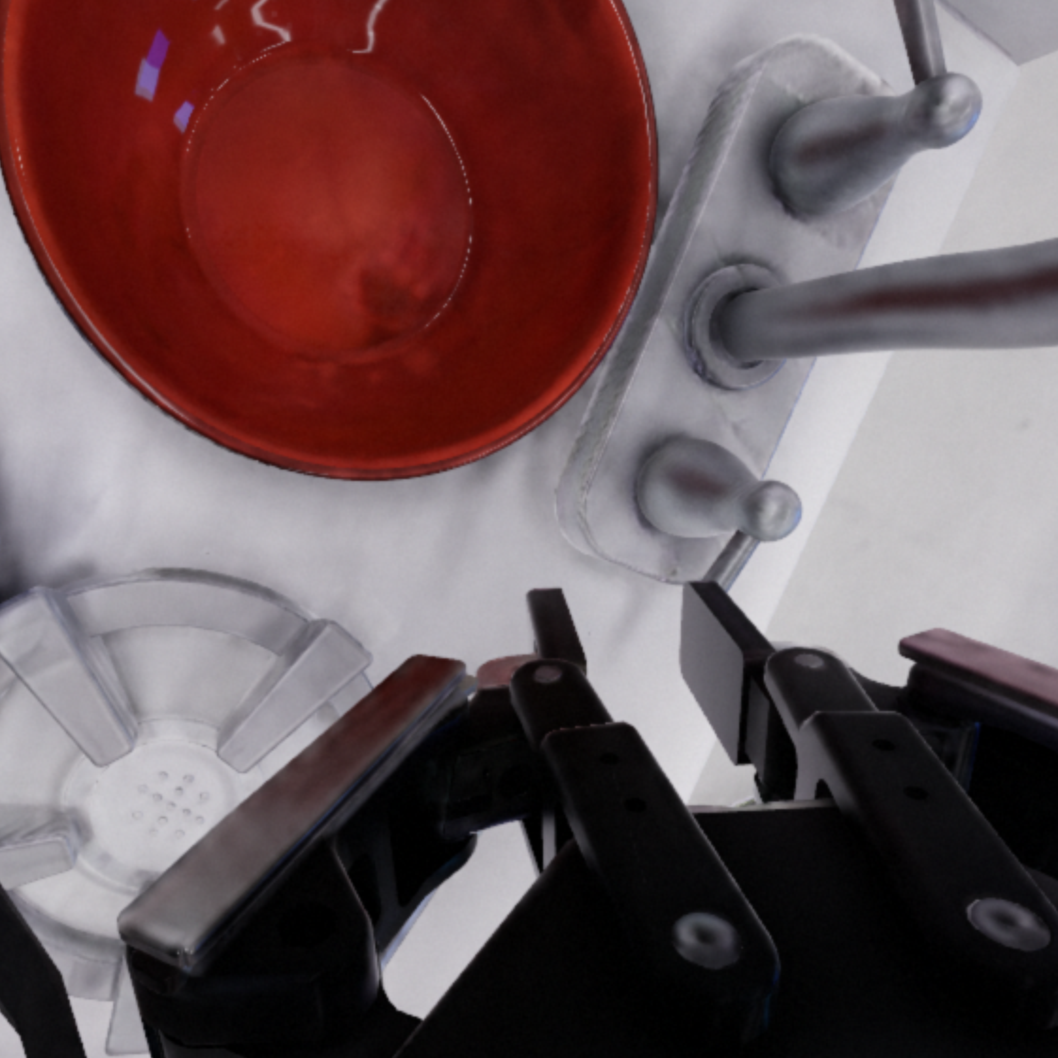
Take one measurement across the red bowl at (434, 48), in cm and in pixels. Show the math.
Physical size ≈ 15.8 cm
Opposite edges: (0, 166), (659, 166)
Size in the image = 659 − 0 = 659 px
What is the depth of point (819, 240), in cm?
23.0
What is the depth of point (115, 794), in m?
0.214
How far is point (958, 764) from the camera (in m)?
0.115
